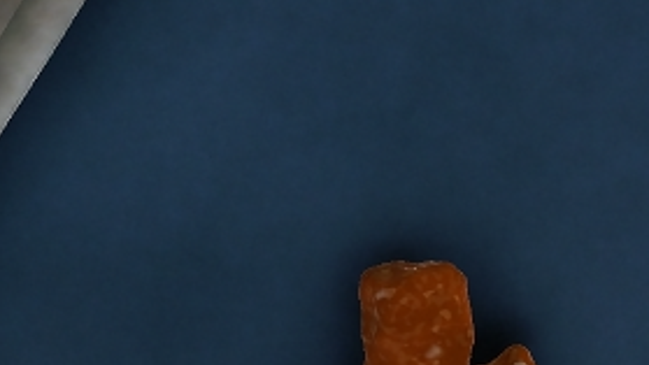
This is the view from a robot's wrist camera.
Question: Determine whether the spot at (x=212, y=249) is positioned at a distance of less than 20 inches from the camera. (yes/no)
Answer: yes

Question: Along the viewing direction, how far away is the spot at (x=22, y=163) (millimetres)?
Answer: 175 millimetres or so.

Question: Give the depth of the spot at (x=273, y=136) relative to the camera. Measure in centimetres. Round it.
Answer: I'd say 18 centimetres.

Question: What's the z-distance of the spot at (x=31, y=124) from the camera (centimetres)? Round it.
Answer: Approximately 17 centimetres.

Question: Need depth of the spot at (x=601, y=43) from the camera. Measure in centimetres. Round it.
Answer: Its depth is about 18 centimetres.

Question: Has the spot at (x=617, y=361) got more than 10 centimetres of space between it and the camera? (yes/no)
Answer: yes

